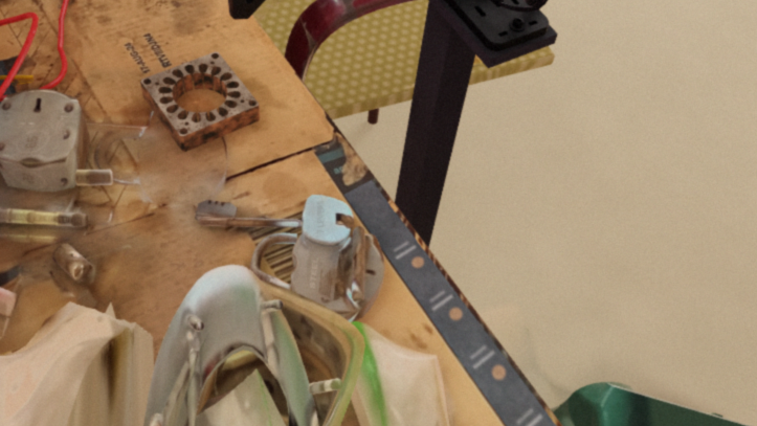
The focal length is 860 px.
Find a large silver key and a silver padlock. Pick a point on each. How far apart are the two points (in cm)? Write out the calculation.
Large silver key: pixel (319, 223), depth ≈ 66.7 cm
Silver padlock: pixel (56, 142), depth ≈ 65.6 cm
Offset across the image ≈ 20.9 cm
Depth offset = 66.7 - 65.6 = 1.1 cm
Total distance = √(offset across the image² + depth offset²) = √(20.9² + 1.1²) = 20.9 cm
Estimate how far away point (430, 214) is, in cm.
116.1
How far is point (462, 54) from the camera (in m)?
0.916
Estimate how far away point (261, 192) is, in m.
0.699
